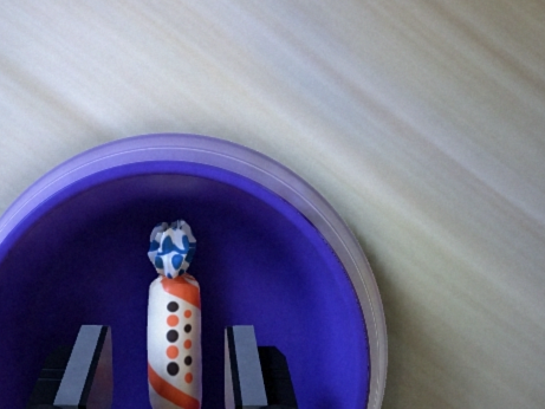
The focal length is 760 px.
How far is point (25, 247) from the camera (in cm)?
19.0
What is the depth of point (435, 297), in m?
0.220
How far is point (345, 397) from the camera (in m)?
0.186
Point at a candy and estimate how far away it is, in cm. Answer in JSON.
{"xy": [176, 381], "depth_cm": 19.7}
